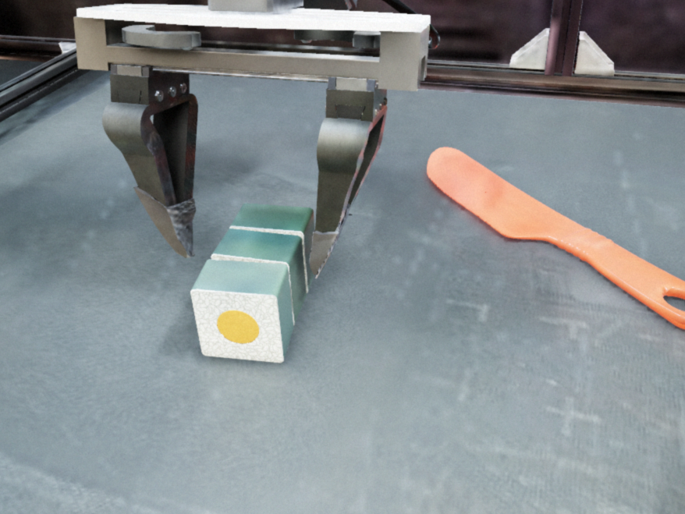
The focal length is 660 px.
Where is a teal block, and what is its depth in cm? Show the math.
Position in the image: (253, 327)
Opposite edges: (193, 307), (292, 314)
Span in pixels = sqrt((292 - 193)**2 + (314 - 307)**2) = 99 px
Real span ~ 4.4 cm
Distance from the camera = focal length * real span / span in pixels = 660 * 4.4 / 99 = 29.3 cm
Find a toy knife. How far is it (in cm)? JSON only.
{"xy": [468, 189], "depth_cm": 39.4}
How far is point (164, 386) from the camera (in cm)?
27.6
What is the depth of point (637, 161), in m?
0.416
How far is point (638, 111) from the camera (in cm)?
48.1
